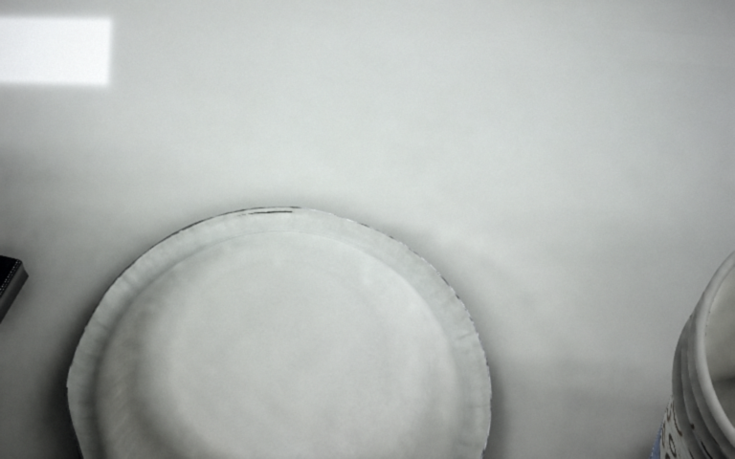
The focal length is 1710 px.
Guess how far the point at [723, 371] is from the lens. 592mm
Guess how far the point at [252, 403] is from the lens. 581mm
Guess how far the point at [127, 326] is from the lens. 606mm
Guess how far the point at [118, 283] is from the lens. 633mm
